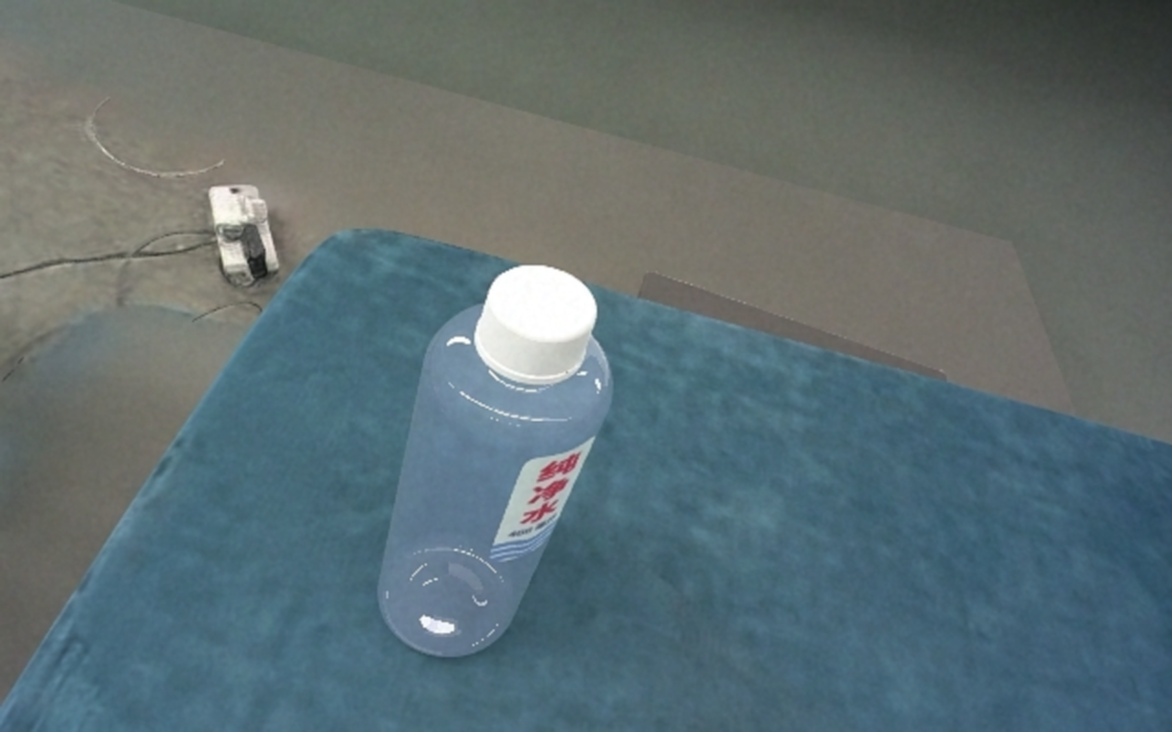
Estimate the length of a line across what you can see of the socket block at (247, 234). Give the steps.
True size ≈ 9.0 cm
Endpoints: (218, 240), (269, 230)
Size in the image = √((269 − 218)² + (240 − 230)²) = 52 px
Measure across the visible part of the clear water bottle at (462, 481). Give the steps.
True size ≈ 5.3 cm
Endpoints: (403, 464), (562, 510)
Size in the image = √((562 − 403)² + (510 − 464)²) = 166 px
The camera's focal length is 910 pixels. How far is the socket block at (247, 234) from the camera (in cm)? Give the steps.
Depth = focal length × true size ÷ size in the image = 910 × 9.0 ÷ 52 = 157.5 cm
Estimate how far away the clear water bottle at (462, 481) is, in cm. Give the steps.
Depth = focal length × true size ÷ size in the image = 910 × 5.3 ÷ 166 = 29.1 cm
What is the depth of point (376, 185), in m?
1.873
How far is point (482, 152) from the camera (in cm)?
204.6
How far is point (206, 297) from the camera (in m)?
1.549
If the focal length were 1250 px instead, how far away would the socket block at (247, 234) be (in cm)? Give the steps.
Depth = focal length × true size ÷ size in the image = 1250 × 9.0 ÷ 52 = 216.3 cm
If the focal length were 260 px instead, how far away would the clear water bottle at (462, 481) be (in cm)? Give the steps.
Depth = focal length × true size ÷ size in the image = 260 × 5.3 ÷ 166 = 8.3 cm
